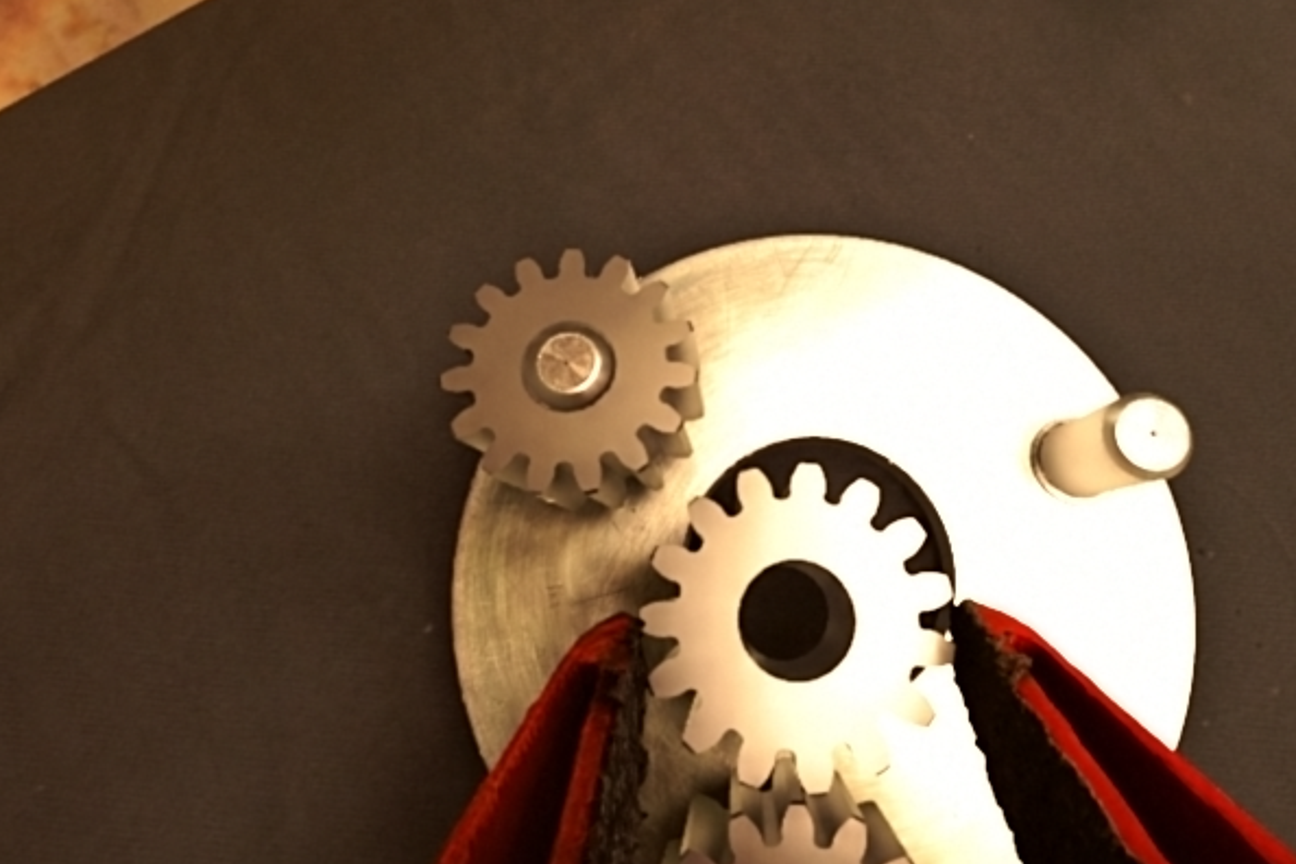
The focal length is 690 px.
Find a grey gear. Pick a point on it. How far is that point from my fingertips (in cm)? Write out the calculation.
Where the fingertips would meet: pixel (796, 655), depth ≈ 9.9 cm
Grey gear: pixel (884, 657), depth ≈ 9.0 cm
Forward = object depth - fingertip depth = 9.0 - 9.9 = -0.9 cm
Right of the fingertips ≈ 1.1 cm
Down from the fingertips ≈ -0.2 cm
Distance = √(forward² + right² + down²) = √((-0.9)² + 1.1² + (-0.2)²) = 1.4 cm
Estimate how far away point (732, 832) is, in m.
0.095
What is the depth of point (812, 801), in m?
0.114
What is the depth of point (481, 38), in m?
0.166
